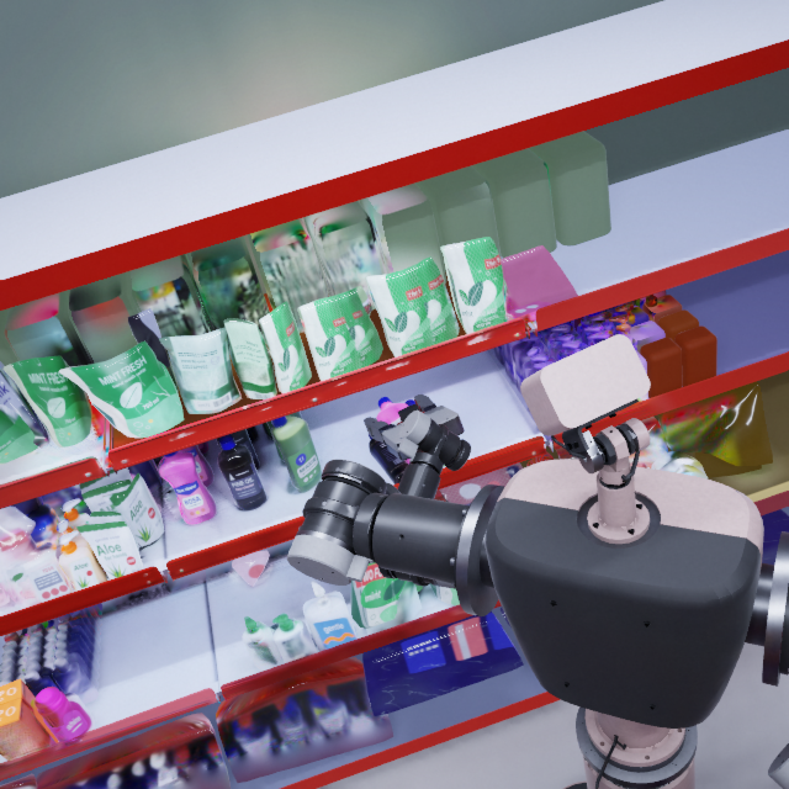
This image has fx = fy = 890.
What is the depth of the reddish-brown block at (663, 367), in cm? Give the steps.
Physical size ~ 11.8 cm
Edges: (658, 340), (668, 391)
Size in the image = sqrt((668 - 658)**2 + (391 - 340)**2) = 52 px
Distance = focal length * physical size / size in the image = 890 * 11.8 / 52 = 202.0 cm
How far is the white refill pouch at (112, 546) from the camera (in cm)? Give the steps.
Physical size ~ 9.4 cm
Edges: (93, 553), (134, 540)
Size in the image = sqrt((134 - 93)**2 + (553 - 540)**2) = 43 px
Distance = focal length * physical size / size in the image = 890 * 9.4 / 43 = 194.6 cm
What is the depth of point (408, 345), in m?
1.727
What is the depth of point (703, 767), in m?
2.071
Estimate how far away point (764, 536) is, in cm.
222.6
